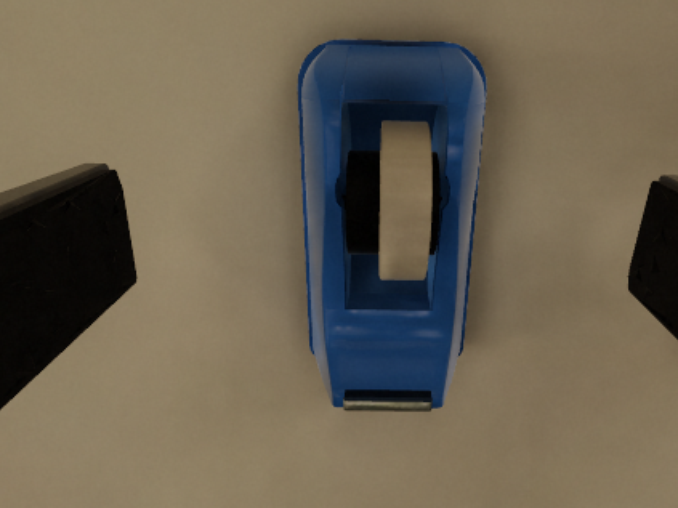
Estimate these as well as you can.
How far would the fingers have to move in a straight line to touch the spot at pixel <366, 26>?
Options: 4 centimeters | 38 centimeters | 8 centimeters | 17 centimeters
8 centimeters
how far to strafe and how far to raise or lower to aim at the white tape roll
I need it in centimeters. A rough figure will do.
right by 1 centimeter, then down by 1 centimeter
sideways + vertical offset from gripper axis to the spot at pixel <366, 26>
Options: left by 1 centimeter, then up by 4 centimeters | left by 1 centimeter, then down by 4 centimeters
left by 1 centimeter, then up by 4 centimeters
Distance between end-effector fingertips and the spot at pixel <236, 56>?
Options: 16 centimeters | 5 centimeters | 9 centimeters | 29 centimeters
9 centimeters
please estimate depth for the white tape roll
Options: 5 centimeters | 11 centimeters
11 centimeters
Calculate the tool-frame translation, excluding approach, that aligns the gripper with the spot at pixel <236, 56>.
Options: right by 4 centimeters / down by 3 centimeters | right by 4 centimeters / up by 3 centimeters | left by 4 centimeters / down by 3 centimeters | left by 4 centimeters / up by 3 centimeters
left by 4 centimeters / up by 3 centimeters
